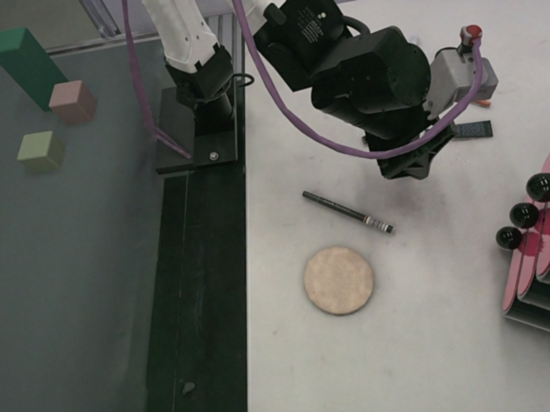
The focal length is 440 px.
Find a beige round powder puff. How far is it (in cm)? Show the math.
Location: (348, 285)
Opposite edges: (303, 280), (373, 280)
Span in pixels = 373 - 303 = 70 px
Actual span ~ 9.2 cm
Depth = focal length * actual span / span in pixels = 440 * 9.2 / 70 = 57.8 cm
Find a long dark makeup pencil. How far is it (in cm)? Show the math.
Location: (331, 205)
Opposite edges: (302, 193), (392, 230)
Span in pixels = sqrt((392 - 302)**2 + (230 - 193)**2) = 97 px
Actual span ~ 14.3 cm
Depth = focal length * actual span / span in pixels = 440 * 14.3 / 97 = 64.9 cm
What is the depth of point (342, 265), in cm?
59.2
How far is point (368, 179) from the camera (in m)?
0.663
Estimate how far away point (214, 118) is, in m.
0.706
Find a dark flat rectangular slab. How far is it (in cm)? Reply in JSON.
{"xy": [477, 129], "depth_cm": 66.0}
